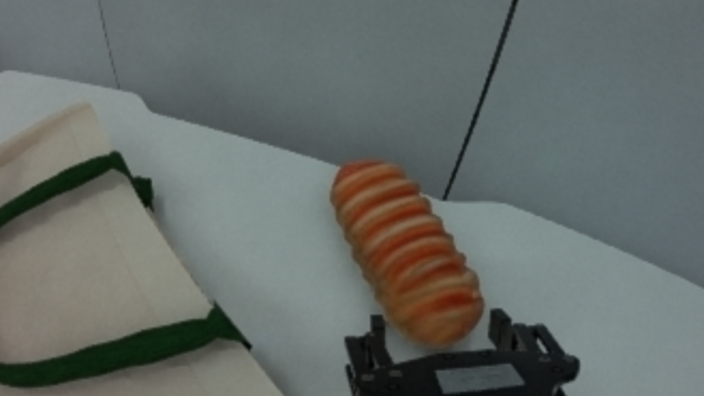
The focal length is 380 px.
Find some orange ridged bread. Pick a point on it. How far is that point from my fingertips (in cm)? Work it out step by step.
Where the fingertips would meet: at (437, 326), depth ≈ 19.8 cm
Orange ridged bread: at (409, 242), depth ≈ 23.1 cm
Forward = object depth − fingertip depth = 23.1 − 19.8 = 3.3 cm
Right of the fingertips ≈ -1.1 cm
Down from the fingertips ≈ -4.5 cm
Total distance = √(forward² + right² + down²) = √(3.3² + (-1.1)² + (-4.5)²) = 5.7 cm
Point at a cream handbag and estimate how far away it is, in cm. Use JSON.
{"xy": [78, 367], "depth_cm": 12.8}
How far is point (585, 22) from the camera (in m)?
0.187
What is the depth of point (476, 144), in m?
0.290
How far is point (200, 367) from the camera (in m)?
0.145
